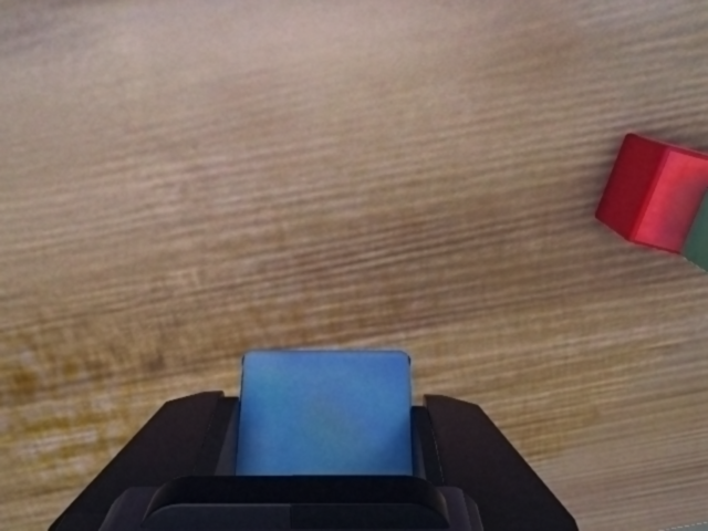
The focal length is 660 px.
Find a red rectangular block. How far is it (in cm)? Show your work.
Position in the image: (669, 185)
Edges: (634, 243), (672, 145)
Apparent span = sqrt((672 - 634)^2 + (243 - 145)^2) = 105 px
Physical span ≈ 2.9 cm
Distance = focal length * physical span / apparent span = 660 * 2.9 / 105 = 18.2 cm
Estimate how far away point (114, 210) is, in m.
0.22
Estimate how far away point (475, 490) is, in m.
0.09
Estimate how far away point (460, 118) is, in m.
0.21
